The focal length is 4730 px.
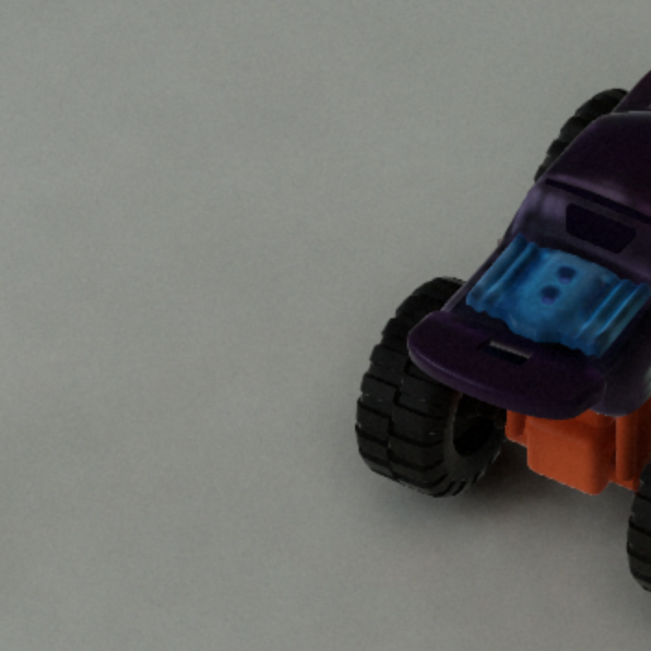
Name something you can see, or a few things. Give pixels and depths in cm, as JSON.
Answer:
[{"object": "toy monster truck", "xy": [565, 356], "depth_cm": 56.7}]

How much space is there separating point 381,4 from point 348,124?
0.084 ft

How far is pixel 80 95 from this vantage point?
0.67 meters

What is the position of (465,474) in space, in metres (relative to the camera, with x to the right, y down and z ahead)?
(0.018, 0.019, 0.604)

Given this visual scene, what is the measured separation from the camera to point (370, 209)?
2.130 feet

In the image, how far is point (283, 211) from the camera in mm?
650

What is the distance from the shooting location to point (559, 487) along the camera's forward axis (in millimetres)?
610

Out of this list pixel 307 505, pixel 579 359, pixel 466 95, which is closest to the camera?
pixel 579 359

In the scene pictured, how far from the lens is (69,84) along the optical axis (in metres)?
0.67

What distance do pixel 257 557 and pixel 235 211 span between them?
0.07 m

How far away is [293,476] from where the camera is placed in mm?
615

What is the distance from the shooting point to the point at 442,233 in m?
0.65

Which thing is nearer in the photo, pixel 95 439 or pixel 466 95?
pixel 95 439

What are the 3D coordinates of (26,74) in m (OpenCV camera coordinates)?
(-0.043, -0.036, 0.674)

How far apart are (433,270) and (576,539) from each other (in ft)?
0.17

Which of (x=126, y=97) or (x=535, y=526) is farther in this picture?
(x=126, y=97)

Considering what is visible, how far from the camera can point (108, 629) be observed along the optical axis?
0.60 meters

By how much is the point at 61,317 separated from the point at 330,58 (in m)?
0.06
